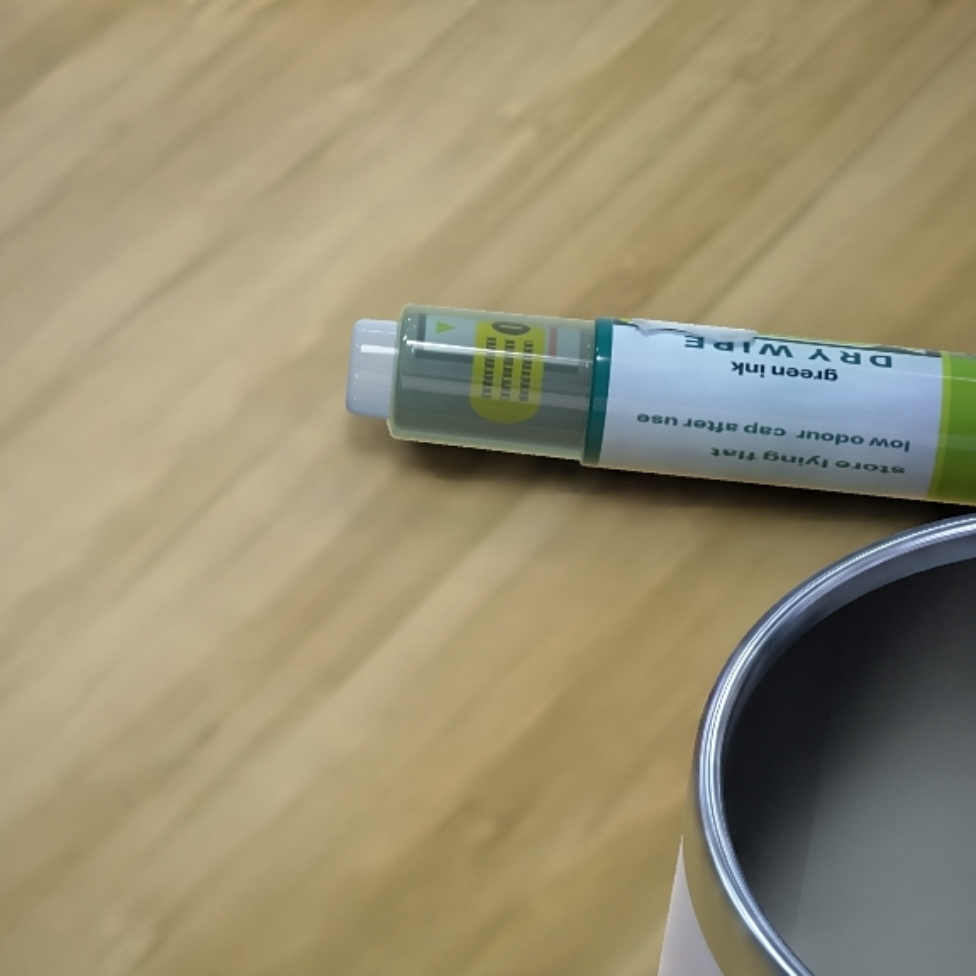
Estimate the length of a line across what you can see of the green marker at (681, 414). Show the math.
Actual size ≈ 2.0 cm
Opposite edges: (675, 474), (691, 323)
Apparent size = √((691 − 675)² + (474 − 323)²) = 152 px
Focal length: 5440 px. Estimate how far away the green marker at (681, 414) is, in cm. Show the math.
Depth = focal length × actual size ÷ apparent size = 5440 × 2.0 ÷ 152 = 71.6 cm
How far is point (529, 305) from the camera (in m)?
0.737
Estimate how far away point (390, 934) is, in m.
0.646
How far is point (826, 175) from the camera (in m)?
0.764
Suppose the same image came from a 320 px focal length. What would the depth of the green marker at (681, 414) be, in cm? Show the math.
Depth = focal length × actual size ÷ apparent size = 320 × 2.0 ÷ 152 = 4.2 cm
